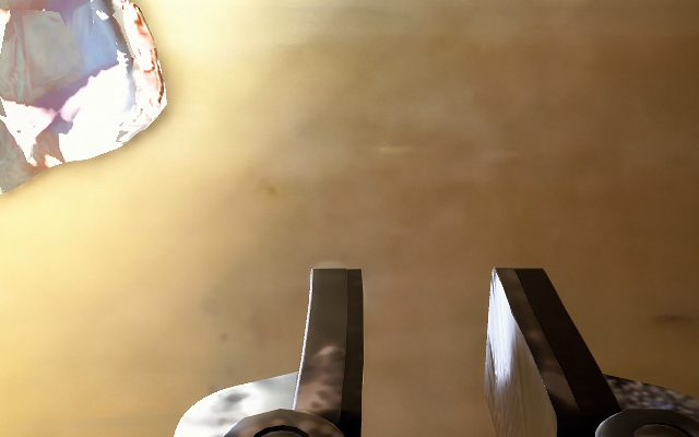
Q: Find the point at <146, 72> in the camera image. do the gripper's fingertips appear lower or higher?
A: lower
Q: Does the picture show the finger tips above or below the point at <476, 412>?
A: above
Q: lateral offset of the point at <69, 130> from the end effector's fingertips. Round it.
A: left by 0.09 m
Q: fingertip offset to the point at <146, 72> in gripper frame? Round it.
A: left by 0.07 m, up by 0.01 m, forward by 0.13 m
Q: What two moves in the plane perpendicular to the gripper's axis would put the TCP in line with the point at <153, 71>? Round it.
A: left by 0.07 m, up by 0.01 m
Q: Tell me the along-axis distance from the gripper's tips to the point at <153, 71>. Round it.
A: approx. 0.13 m
